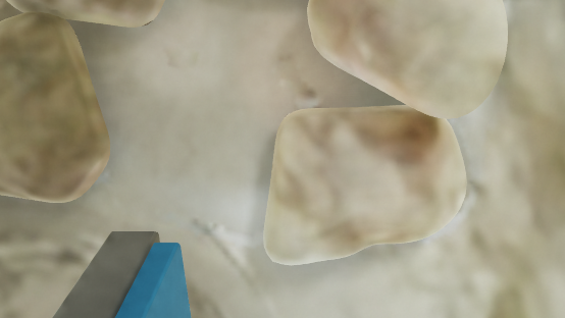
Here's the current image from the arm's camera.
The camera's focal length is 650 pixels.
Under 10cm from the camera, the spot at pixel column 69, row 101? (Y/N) N
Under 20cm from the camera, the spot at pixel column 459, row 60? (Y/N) Y
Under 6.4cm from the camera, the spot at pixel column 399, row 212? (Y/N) N
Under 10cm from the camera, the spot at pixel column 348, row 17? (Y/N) N
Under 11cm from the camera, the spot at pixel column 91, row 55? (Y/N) N
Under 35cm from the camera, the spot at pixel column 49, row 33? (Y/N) Y
